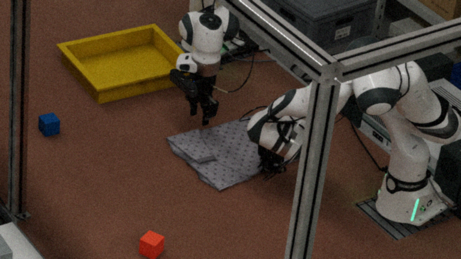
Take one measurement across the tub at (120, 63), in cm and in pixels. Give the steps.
Physical span ≈ 38.4 cm
Opposite edges: (72, 75), (183, 51)
Span in pixels = √((183 − 72)² + (75 − 51)²) = 114 px
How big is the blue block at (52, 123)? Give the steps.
Physical span ≈ 7.3 cm
Opposite edges: (38, 127), (60, 122)
Span in pixels = √((60 − 38)² + (127 − 122)²) = 23 px
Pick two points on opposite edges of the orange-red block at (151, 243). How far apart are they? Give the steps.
Physical span ≈ 7.1 cm
Opposite edges: (146, 256), (156, 233)
Span in pixels = √((156 − 146)² + (256 − 233)²) = 25 px
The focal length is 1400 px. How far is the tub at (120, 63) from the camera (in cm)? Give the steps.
Depth = focal length × physical span / span in pixels = 1400 × 38.4 / 114 = 471.6 cm
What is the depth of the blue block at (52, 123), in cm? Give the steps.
Depth = focal length × physical span / span in pixels = 1400 × 7.3 / 23 = 444.3 cm
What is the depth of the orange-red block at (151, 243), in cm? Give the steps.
Depth = focal length × physical span / span in pixels = 1400 × 7.1 / 25 = 397.6 cm
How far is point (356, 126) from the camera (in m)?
4.586
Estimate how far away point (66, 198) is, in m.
4.100
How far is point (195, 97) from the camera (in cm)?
432.0
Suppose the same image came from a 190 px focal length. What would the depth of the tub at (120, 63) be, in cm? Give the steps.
Depth = focal length × physical span / span in pixels = 190 × 38.4 / 114 = 64.0 cm
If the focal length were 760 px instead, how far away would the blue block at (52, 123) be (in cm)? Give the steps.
Depth = focal length × physical span / span in pixels = 760 × 7.3 / 23 = 241.2 cm
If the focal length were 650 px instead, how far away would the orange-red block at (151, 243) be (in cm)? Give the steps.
Depth = focal length × physical span / span in pixels = 650 × 7.1 / 25 = 184.6 cm
